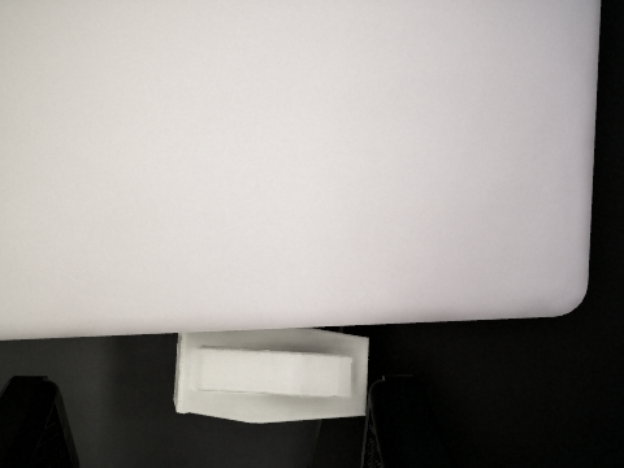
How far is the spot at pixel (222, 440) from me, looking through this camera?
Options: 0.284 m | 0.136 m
0.136 m
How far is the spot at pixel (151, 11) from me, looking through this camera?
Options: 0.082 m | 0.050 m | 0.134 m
0.082 m
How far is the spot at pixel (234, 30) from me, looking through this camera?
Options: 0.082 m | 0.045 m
0.082 m
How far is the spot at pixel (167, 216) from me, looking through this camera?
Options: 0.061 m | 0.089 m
0.089 m
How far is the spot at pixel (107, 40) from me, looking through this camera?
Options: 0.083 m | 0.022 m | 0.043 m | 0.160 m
0.083 m
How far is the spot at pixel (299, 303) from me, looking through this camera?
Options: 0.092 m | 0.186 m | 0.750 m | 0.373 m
0.092 m
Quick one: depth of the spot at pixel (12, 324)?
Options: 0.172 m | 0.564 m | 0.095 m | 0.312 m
0.095 m
